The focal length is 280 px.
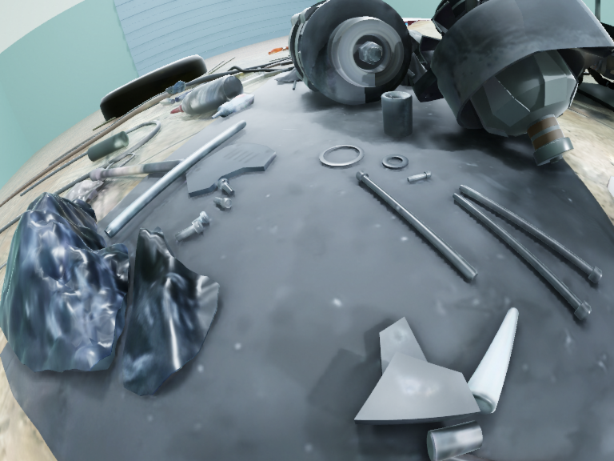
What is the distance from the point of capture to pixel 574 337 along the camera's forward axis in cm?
7.5

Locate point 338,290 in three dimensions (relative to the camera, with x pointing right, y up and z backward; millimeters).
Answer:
(14, -27, -125)

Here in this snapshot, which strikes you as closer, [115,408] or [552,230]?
[115,408]

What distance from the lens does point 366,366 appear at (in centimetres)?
9.6

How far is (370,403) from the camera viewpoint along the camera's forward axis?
7.0 cm

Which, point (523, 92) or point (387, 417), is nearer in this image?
point (387, 417)

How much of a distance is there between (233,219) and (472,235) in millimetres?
145

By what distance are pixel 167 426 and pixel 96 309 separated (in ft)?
0.253

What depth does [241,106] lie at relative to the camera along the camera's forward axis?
366 millimetres

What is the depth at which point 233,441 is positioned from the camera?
80mm

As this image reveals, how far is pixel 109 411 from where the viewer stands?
8.9 centimetres

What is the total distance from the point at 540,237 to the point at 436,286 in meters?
0.072

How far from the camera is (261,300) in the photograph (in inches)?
5.04

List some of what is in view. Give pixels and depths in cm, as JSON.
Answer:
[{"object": "small black bag", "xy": [172, 341], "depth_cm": 10.4}, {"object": "black plastic bag", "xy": [44, 329], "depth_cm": 10.6}, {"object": "grey alternator", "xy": [340, 61], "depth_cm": 23.7}, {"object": "white glue bottle", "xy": [239, 102], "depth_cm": 36.2}, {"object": "grey angular block", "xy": [413, 382], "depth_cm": 7.2}]

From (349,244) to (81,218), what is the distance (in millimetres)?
221

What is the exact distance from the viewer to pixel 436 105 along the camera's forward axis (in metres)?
0.275

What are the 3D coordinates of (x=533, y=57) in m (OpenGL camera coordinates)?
(0.150, 0.114, -0.114)
